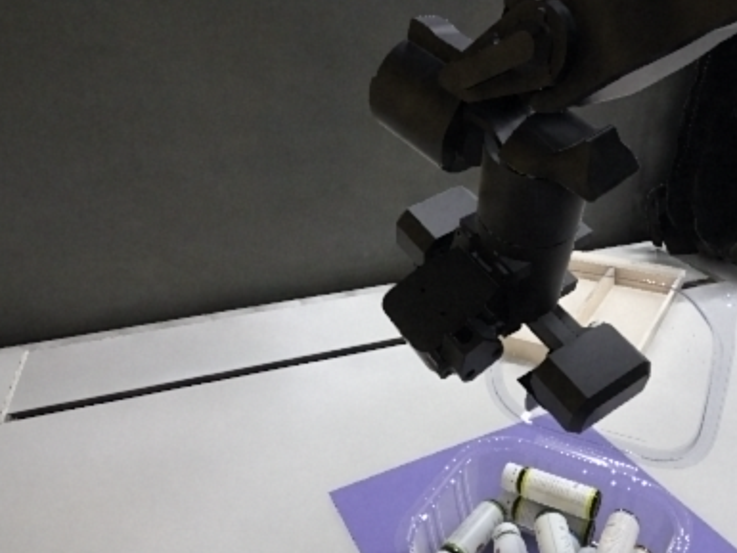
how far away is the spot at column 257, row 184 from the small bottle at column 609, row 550 61.6 cm
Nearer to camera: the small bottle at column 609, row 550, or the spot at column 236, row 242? The small bottle at column 609, row 550
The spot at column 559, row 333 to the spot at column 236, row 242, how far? 59.7 cm
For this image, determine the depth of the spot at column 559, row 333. 37.6 cm
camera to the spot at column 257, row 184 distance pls 87.6 cm
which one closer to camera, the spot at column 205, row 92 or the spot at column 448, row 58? The spot at column 448, row 58
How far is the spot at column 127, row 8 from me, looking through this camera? 77.2 cm
